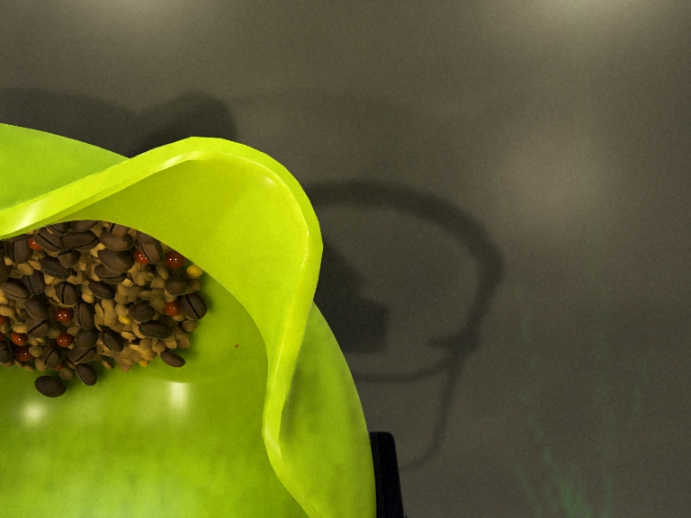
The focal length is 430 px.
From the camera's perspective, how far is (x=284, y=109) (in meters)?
0.157

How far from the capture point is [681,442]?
0.746ft

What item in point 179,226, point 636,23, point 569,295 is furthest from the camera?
point 569,295

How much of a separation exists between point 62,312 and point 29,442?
6.1 centimetres

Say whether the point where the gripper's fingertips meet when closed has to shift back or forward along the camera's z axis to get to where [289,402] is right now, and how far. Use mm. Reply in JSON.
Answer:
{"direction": "back", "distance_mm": 54}

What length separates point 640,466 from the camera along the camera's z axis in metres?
0.241

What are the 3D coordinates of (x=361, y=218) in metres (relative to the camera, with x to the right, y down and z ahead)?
(0.007, -0.017, 0.177)

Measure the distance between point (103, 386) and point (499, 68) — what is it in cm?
20.4

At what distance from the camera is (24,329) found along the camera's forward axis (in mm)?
163

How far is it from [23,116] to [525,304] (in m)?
0.223

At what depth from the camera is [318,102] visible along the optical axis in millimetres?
155

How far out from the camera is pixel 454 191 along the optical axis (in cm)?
16.7

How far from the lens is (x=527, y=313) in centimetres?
19.4

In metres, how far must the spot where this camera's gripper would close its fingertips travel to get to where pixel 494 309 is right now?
0.104

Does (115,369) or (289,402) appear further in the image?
(115,369)

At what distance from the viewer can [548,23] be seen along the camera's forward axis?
13.5 centimetres

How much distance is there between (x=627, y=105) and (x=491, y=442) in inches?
7.32

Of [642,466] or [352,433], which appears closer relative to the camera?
[352,433]

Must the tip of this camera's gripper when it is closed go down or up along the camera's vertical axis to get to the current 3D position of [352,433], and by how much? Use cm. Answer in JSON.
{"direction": "up", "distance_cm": 1.8}

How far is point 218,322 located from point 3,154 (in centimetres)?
11.5

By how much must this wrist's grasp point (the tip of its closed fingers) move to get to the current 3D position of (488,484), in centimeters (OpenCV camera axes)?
(8.4, 8.7, 14.6)

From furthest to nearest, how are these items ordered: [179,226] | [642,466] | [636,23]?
[642,466] → [636,23] → [179,226]

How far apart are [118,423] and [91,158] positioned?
154 mm

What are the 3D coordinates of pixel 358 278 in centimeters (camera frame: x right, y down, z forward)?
(0.6, 0.9, 19.3)

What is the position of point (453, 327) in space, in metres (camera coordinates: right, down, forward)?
(0.051, 0.033, 0.203)

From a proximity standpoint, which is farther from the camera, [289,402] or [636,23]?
[636,23]

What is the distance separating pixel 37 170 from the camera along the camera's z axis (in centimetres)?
6.5
